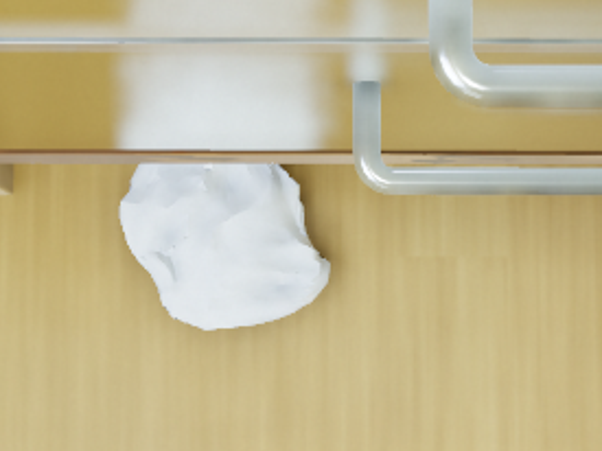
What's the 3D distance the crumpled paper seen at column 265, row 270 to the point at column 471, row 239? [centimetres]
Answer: I'd say 12.6 cm.
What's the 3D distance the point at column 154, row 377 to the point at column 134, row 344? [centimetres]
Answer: I'd say 2.2 cm.
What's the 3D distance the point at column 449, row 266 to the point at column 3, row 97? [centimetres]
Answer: I'd say 39.8 cm.
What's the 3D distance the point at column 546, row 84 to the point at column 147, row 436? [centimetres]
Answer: I'd say 61.7 cm.
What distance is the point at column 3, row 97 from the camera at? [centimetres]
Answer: I'd estimate 63.2 cm.
